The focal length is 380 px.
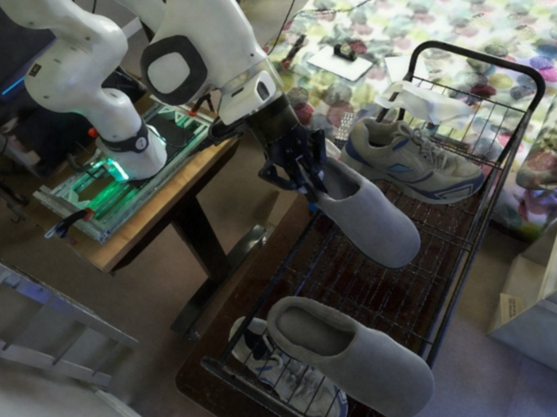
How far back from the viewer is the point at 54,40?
1.204m

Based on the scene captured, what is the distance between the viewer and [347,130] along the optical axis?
1.079 meters

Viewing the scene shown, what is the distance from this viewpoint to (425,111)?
0.844 metres

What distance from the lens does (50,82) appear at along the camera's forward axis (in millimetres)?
814

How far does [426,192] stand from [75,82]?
0.747 m

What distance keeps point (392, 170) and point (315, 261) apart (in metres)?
0.287

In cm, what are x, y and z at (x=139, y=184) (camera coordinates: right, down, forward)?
(-39.5, -6.8, 112.7)

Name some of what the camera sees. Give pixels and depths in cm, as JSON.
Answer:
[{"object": "black metal shoe rack", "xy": [515, 142], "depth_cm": 76.8}, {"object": "grey slide", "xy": [326, 332], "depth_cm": 57.0}, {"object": "white clipboard", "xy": [337, 63], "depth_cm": 203.1}, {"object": "grey blue sneaker", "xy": [415, 171], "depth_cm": 67.6}, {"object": "white tissue", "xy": [431, 111], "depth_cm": 82.4}]

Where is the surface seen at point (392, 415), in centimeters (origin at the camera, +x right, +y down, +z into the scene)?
(15.6, 28.4, 49.2)

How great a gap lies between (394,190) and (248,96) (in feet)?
2.396

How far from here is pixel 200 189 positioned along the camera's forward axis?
1.253 meters

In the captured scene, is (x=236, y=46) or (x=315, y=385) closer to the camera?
(x=236, y=46)

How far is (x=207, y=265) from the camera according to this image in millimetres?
1548

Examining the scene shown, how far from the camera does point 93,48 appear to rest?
864mm

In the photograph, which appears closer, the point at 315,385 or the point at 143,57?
the point at 143,57

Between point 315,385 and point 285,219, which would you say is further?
point 285,219

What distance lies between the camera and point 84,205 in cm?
111.6

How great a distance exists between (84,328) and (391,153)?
1.272 meters
